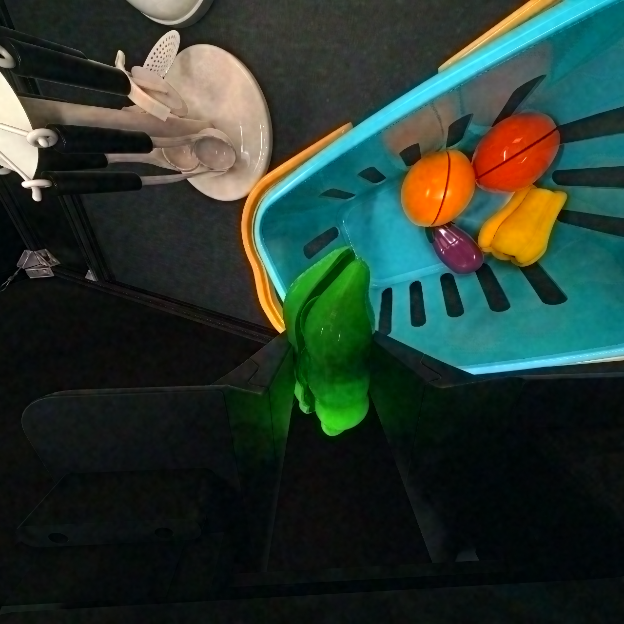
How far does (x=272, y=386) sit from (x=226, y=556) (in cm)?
3.0

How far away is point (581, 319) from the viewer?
0.167m

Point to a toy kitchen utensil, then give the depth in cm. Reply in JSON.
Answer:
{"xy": [14, 55], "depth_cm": 11.9}

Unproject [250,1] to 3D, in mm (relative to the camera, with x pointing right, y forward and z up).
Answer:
(-54, 219, 271)

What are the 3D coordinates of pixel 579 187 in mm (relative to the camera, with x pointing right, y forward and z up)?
(193, 181, 90)

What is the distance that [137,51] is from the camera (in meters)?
0.269

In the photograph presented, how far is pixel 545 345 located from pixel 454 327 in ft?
0.194

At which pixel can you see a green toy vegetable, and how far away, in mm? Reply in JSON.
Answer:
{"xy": [352, 322], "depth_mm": 72}

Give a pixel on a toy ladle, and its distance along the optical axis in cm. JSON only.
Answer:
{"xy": [213, 157], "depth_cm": 26.2}

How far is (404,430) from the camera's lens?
7.0 centimetres

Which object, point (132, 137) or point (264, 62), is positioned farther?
point (264, 62)

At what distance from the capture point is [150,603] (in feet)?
0.097

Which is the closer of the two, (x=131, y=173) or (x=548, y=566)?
(x=548, y=566)

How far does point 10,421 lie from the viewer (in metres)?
0.277

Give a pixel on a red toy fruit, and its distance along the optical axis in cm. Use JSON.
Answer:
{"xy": [507, 138], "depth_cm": 17.4}

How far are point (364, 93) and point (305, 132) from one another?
6.3 cm

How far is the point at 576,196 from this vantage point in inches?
7.32

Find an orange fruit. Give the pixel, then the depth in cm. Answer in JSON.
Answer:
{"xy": [458, 168], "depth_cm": 18.7}

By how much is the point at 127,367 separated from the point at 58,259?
366mm

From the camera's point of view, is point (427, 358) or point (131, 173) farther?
point (131, 173)

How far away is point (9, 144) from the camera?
133 millimetres

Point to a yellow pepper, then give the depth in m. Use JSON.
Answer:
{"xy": [514, 236], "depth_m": 0.195}

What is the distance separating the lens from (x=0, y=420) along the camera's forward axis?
277mm
